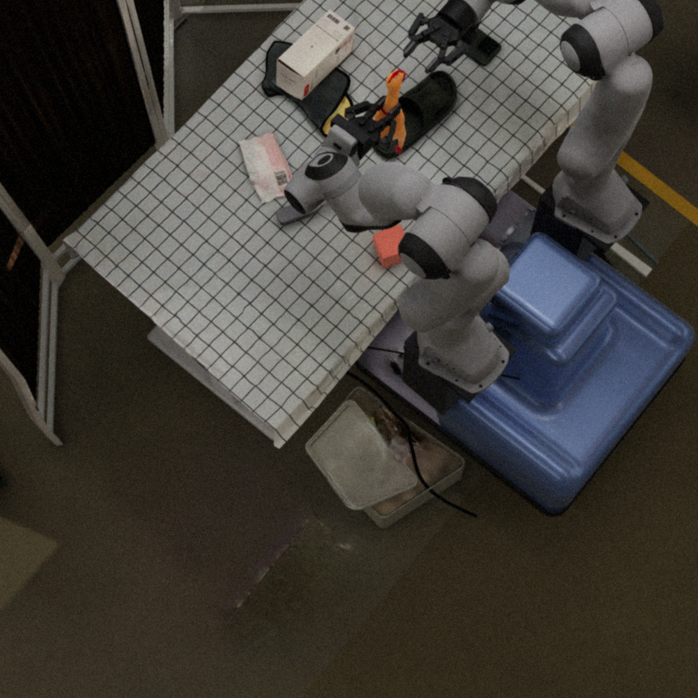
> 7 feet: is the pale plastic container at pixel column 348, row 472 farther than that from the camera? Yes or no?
Yes
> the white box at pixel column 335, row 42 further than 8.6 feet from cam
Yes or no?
Yes
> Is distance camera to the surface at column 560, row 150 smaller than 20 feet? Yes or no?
Yes
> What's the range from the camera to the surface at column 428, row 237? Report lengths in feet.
~8.8 feet
